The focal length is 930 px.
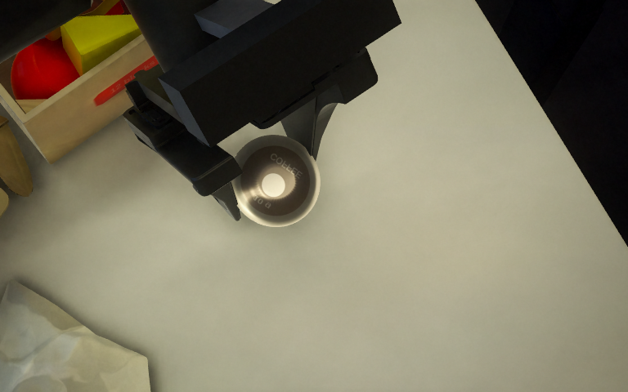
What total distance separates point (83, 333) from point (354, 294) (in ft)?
0.50

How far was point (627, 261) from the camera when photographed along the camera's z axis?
549 millimetres

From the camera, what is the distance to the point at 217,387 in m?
0.52

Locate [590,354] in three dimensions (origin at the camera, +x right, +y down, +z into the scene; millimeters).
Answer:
(158, 91, 530)

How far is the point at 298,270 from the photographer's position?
1.772 ft

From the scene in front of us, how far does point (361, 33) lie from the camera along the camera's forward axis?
0.35 m

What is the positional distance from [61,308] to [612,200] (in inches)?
40.42

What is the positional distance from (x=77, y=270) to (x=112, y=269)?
0.02 metres

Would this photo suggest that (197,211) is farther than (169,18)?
Yes

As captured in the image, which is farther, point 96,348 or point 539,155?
point 539,155

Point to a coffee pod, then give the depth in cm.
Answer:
[276, 175], 49.6 cm

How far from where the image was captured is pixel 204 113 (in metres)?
0.34

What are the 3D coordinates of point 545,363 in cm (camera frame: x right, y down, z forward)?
(13.1, 9.6, 52.7)

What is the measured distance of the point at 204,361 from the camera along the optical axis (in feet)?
1.71

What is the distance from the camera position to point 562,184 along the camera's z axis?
56.4cm

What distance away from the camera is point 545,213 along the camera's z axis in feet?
1.83

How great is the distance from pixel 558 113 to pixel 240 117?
3.769ft

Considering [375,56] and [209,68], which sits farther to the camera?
[375,56]
